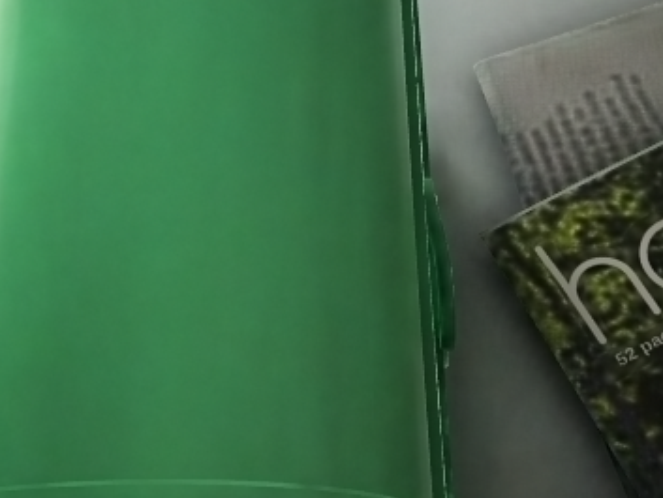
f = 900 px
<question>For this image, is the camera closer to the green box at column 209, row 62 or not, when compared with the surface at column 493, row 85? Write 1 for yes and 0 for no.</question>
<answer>1</answer>
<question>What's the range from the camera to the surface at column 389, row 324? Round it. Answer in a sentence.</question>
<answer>The depth of the surface at column 389, row 324 is 12 cm.</answer>
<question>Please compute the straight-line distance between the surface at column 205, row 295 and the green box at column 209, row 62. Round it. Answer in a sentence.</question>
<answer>The straight-line distance between the surface at column 205, row 295 and the green box at column 209, row 62 is 3 cm.</answer>
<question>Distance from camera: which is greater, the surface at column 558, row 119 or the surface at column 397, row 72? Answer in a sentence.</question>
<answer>Comparing the surface at column 558, row 119 with the surface at column 397, row 72, the object at greater depth is the surface at column 558, row 119.</answer>
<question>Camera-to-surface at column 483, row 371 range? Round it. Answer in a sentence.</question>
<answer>From the lens, the surface at column 483, row 371 is about 21 cm away.</answer>
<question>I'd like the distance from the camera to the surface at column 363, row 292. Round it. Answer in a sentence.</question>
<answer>The surface at column 363, row 292 has a depth from the camera of 12 cm.</answer>
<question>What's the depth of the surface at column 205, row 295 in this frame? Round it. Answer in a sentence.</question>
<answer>The surface at column 205, row 295 is at a depth of 12 cm.</answer>
